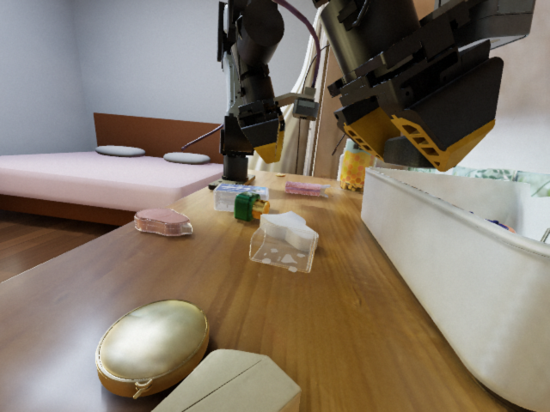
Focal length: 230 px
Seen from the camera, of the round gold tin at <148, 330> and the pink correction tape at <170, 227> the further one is the pink correction tape.
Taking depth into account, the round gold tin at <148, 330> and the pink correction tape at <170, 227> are 160 millimeters apart.
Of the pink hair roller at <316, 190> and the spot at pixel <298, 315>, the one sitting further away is the pink hair roller at <316, 190>.
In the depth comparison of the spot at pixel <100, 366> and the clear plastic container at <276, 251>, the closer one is the spot at pixel <100, 366>.
